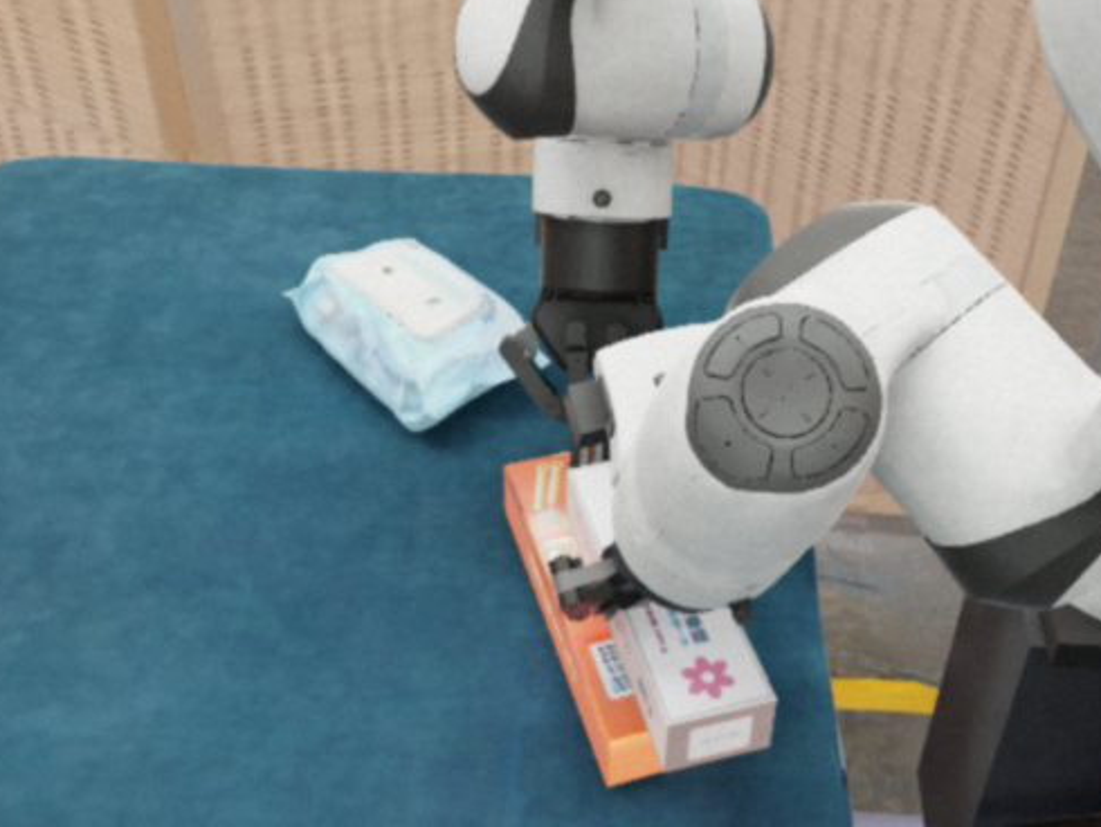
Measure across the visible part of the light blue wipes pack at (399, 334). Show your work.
True size ≈ 11.1 cm
Endpoints: (357, 377), (462, 272)
Apparent size = √((462 - 357)² + (377 - 272)²) = 148 px
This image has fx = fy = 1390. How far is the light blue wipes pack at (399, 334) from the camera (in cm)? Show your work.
Depth = focal length · true size / apparent size = 1390 · 11.1 / 148 = 104.2 cm
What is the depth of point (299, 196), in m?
1.237
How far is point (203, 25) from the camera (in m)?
1.576
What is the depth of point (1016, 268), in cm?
166.3
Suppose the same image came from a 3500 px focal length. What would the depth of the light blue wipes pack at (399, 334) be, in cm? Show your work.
Depth = focal length · true size / apparent size = 3500 · 11.1 / 148 = 262.5 cm
